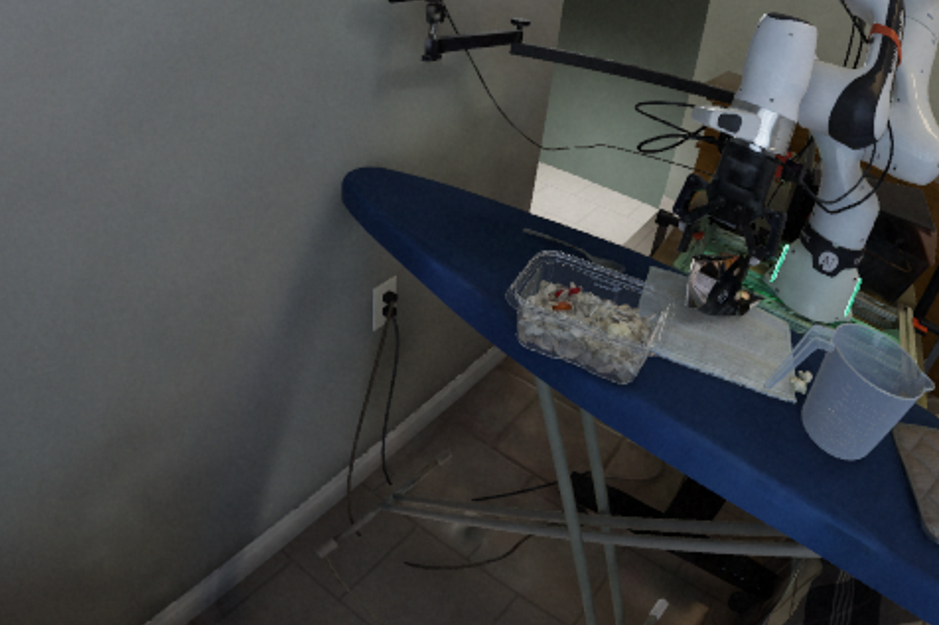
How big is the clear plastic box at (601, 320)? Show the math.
Physical span ≈ 18.3 cm
Edges: (511, 285), (666, 346)
Span in the image = sqrt((666 - 511)^2 + (346 - 285)^2) = 167 px
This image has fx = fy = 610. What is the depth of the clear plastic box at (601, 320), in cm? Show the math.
Distance from the camera = focal length * physical span / span in the image = 610 * 18.3 / 167 = 66.8 cm
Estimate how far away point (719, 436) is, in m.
0.60
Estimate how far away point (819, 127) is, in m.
0.64
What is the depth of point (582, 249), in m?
0.90
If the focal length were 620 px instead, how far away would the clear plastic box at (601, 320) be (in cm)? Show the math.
Distance from the camera = focal length * physical span / span in the image = 620 * 18.3 / 167 = 67.9 cm
